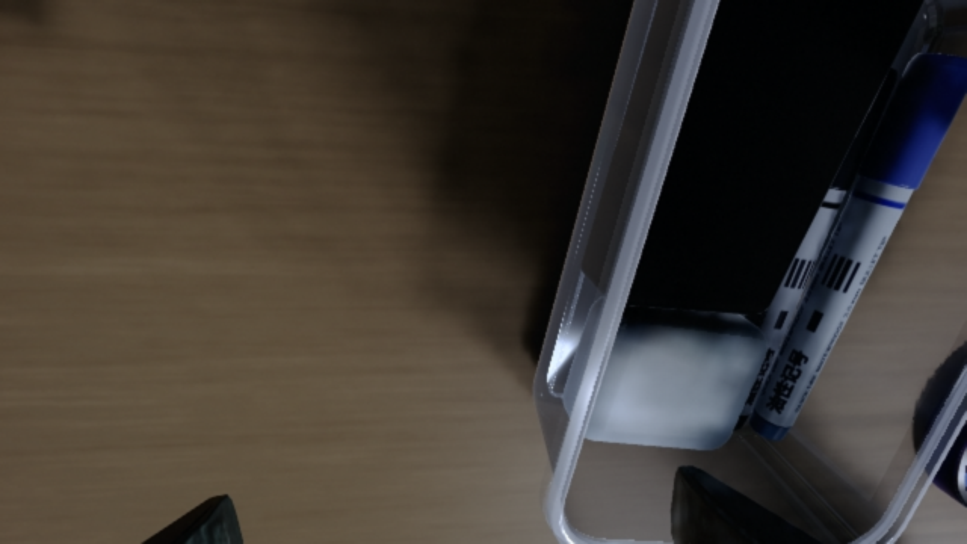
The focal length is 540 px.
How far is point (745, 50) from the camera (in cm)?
15.4
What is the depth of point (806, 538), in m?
0.069
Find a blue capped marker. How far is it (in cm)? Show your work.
Pixel: (911, 138)
Endpoints: (758, 435), (949, 54)
Apparent size = √((949 − 758)² + (435 − 54)²) = 426 px
Physical size ≈ 14.4 cm
Depth = focal length × physical size ÷ apparent size = 540 × 14.4 ÷ 426 = 18.3 cm
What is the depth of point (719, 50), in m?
0.153
